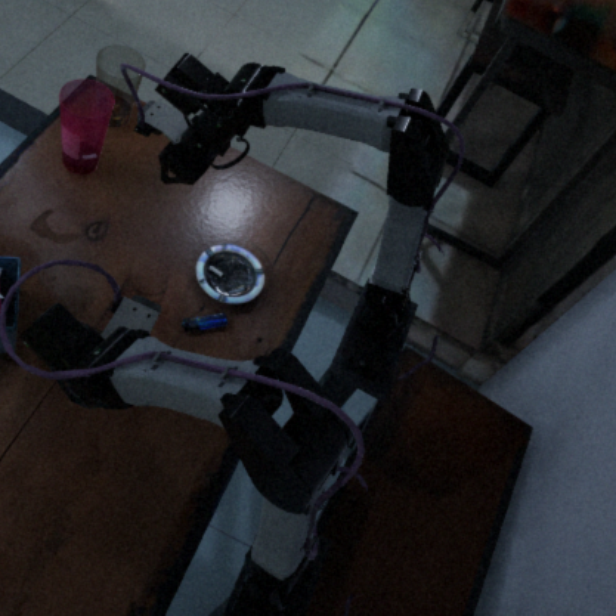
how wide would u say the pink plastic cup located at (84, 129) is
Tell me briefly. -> It's about 7 cm across.
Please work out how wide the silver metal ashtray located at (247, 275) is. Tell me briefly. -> Around 12 cm across.
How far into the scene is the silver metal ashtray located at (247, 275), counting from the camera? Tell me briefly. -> Looks like 131 cm.
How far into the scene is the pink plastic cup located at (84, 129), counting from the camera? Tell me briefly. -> About 122 cm.
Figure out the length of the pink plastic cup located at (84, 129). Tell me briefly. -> About 17 cm.
